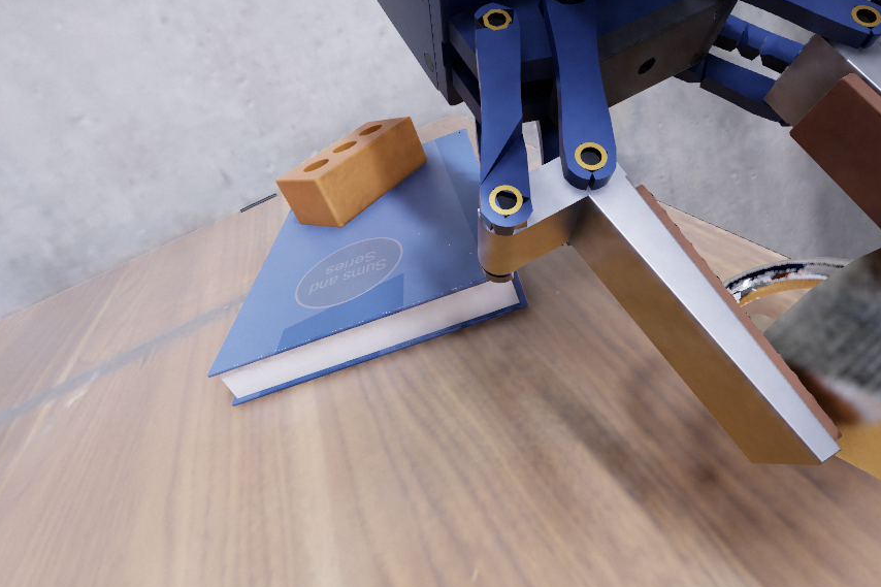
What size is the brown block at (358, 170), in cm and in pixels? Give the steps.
Actual size ≈ 11.1 cm
Edges: (294, 212), (417, 134)
Size in the image = sqrt((417 - 294)^2 + (212 - 134)^2) = 146 px
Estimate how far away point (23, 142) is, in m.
0.47
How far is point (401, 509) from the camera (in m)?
0.18
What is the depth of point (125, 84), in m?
0.48
